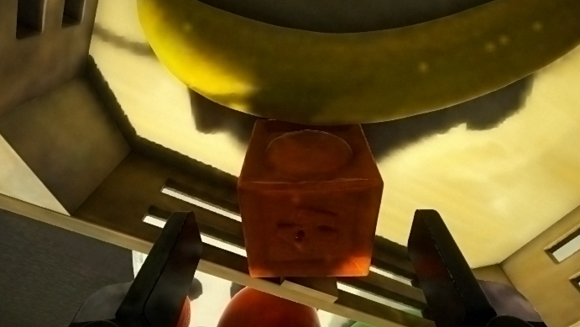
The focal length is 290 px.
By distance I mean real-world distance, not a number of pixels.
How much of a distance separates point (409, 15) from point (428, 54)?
0.04 meters

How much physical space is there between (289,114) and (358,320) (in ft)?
0.40

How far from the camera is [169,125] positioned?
0.15m

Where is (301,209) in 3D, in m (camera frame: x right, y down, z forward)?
(0.005, 0.017, 0.115)

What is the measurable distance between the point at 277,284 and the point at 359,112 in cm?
9.3

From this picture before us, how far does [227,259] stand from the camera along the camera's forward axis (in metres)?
0.14

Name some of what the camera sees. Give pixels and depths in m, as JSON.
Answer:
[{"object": "red block", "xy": [290, 197], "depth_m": 0.113}, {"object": "banana", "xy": [217, 54], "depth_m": 0.097}]

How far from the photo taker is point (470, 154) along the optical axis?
157 mm

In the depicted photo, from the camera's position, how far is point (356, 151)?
0.13m

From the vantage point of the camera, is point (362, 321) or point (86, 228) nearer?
point (86, 228)

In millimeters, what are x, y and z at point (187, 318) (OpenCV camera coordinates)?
(-71, 108, 222)

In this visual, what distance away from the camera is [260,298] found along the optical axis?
204mm

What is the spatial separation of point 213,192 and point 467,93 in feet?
0.44

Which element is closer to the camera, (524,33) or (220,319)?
(524,33)

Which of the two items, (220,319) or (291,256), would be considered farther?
(220,319)

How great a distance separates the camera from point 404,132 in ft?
0.49

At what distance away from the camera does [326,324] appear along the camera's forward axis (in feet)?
0.88

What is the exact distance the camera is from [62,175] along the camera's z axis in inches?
4.85
